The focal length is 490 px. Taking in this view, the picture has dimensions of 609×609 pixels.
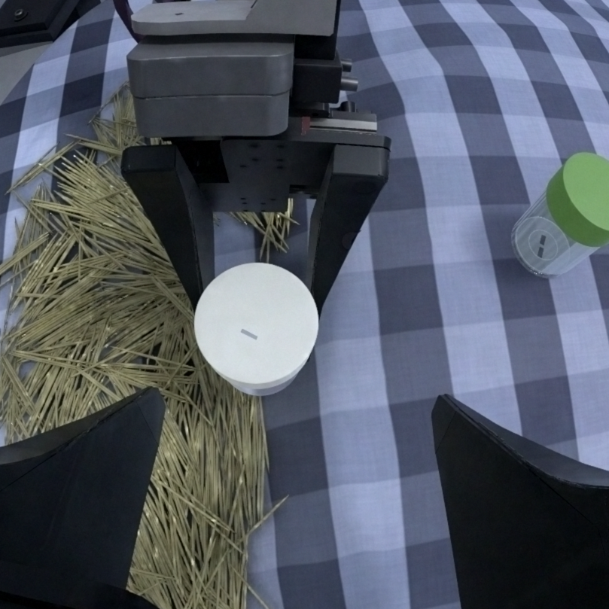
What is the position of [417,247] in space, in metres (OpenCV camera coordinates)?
(0.070, -0.036, 0.300)

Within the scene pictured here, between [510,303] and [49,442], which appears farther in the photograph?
[510,303]

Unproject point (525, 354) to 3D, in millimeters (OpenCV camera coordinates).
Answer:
(135, 29, 280)

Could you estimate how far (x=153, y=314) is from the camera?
307 millimetres

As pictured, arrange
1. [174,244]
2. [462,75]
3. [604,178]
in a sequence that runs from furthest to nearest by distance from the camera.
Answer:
[462,75] > [604,178] > [174,244]

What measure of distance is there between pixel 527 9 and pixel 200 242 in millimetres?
420

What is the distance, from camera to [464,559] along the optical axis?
0.110 meters

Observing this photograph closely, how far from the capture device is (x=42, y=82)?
377mm

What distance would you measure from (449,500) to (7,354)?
0.303 m

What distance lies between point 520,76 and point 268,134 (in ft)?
1.089

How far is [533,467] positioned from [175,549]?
0.809 feet

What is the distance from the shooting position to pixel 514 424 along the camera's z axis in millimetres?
267

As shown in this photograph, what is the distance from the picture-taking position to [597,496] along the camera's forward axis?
59 mm

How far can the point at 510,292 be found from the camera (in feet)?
0.959

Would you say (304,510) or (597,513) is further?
(304,510)

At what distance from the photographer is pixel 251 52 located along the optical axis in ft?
0.356

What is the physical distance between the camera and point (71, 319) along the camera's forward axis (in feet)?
1.004
